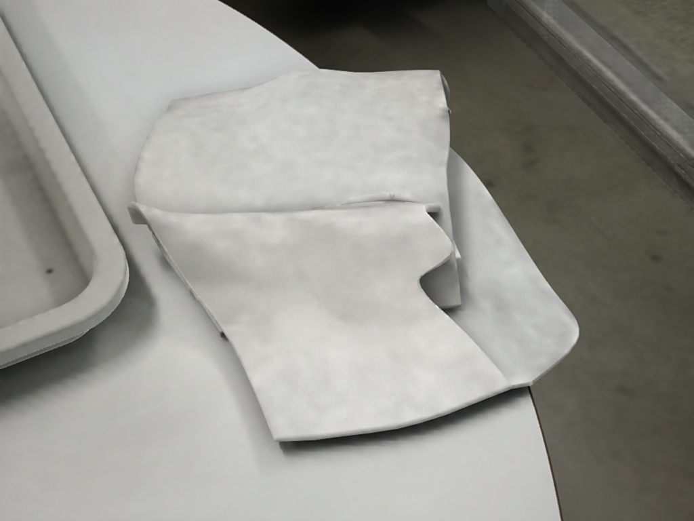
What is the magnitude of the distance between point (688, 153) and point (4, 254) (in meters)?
1.317

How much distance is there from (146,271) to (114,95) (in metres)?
0.128

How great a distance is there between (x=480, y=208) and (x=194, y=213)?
5.15 inches

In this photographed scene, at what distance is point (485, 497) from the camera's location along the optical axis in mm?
364

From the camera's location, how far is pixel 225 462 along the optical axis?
1.223ft

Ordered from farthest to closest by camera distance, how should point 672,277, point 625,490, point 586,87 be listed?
1. point 586,87
2. point 672,277
3. point 625,490

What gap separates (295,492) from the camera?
1.196 ft

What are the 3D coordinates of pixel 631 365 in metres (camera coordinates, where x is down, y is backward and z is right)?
(0.139, -1.314, 0.376)

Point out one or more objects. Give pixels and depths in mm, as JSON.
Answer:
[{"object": "white towel", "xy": [364, 216], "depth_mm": 409}]

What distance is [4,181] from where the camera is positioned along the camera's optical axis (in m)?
0.465

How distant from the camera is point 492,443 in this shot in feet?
1.244

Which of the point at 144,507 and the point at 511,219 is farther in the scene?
the point at 511,219

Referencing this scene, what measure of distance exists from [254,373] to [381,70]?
55.37 inches

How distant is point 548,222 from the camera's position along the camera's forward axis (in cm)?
149.0

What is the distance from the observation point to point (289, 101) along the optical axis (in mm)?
474

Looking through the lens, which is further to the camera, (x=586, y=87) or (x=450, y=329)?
(x=586, y=87)

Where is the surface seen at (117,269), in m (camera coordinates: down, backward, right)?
(0.004, -0.397, -0.092)

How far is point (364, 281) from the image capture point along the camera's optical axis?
0.402 m
